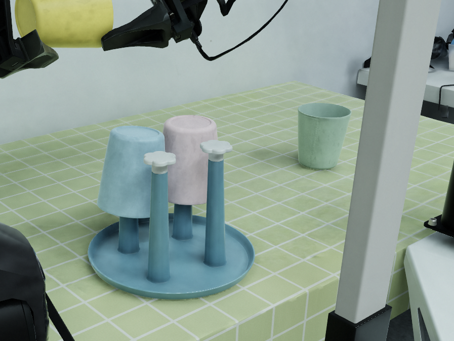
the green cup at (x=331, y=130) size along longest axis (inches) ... 4.1
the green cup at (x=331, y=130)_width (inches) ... 2.6
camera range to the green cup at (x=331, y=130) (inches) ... 36.4
